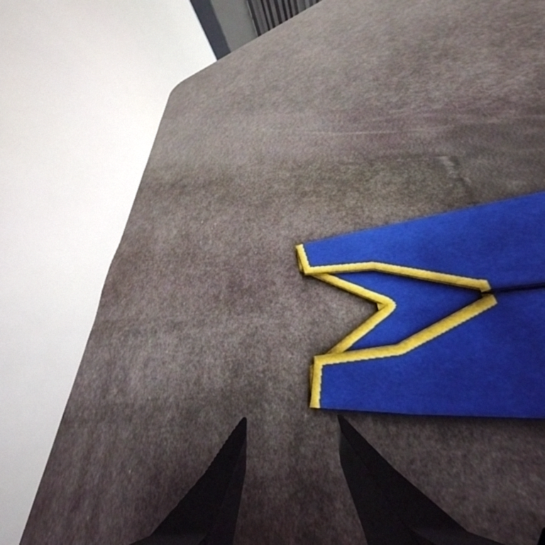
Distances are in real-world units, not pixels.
> Compute the norm of the vector from the point at (x=524, y=223) to the point at (x=128, y=414).
About 0.436 meters
> how far between the point at (x=240, y=157) and the shirt seen at (x=465, y=272)
About 0.358 meters
> How far is the point at (x=524, y=223) from me, looking through this camera?
About 0.172 meters
> Measure how far the point at (x=294, y=133) and the point at (x=485, y=406) are from each other.
About 0.393 meters
> does the point at (x=128, y=414) sit closer to the lens than the point at (x=267, y=389) does
No
> Estimate the camera's range to the shirt seen at (x=465, y=272).
About 0.174 meters
> does the point at (x=248, y=382) exceed 0.5 meters in distance from the camera
No
